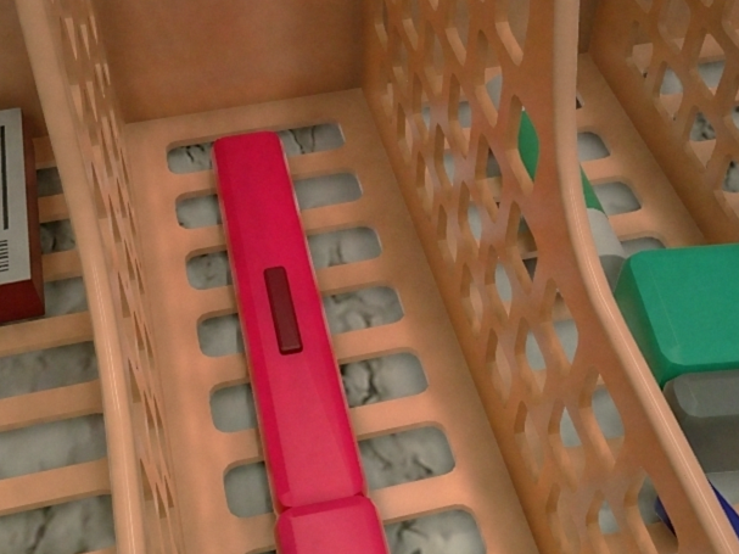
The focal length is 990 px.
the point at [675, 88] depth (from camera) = 0.34 meters.
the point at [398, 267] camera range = 0.28 meters.
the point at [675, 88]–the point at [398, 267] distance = 0.13 meters.
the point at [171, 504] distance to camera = 0.21 meters.
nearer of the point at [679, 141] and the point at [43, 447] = The point at [43, 447].
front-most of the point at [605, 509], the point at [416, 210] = The point at [605, 509].
